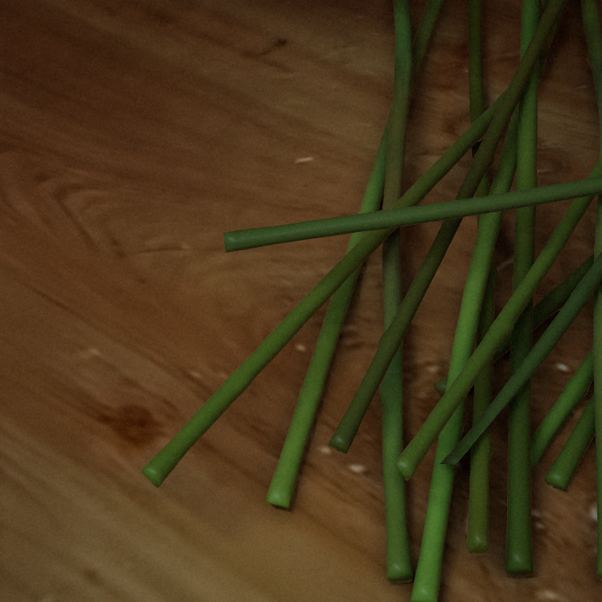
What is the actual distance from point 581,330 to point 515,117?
0.063 m

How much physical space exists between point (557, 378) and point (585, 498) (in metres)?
0.039

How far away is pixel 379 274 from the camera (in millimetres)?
451

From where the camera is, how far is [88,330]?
0.447 meters

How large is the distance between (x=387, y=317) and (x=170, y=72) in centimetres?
14.3

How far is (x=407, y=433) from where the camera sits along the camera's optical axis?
0.409m

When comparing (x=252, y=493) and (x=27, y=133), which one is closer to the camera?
(x=252, y=493)

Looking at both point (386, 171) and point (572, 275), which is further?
point (386, 171)

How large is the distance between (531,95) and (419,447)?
0.126 metres

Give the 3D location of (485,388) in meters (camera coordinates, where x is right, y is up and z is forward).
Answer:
(0.044, -0.021, 0.399)

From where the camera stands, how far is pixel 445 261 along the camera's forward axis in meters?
0.452

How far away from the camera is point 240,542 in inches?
15.36

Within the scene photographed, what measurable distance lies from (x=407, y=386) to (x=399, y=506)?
0.044 m

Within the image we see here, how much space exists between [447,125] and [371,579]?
16.5 cm

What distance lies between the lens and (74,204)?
0.486 m

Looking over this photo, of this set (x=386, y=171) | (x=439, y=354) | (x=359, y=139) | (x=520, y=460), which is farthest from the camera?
(x=359, y=139)

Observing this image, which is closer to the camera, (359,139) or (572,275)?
(572,275)

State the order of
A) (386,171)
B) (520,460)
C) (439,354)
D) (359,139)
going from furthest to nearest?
(359,139) > (386,171) > (439,354) > (520,460)

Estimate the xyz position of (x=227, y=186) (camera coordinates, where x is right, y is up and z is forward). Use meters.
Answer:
(-0.021, 0.033, 0.484)

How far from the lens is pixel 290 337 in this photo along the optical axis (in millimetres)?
401

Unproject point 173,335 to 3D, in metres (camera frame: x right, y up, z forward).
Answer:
(-0.033, -0.009, 0.442)

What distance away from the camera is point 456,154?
0.460 metres

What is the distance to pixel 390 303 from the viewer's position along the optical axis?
16.79 inches
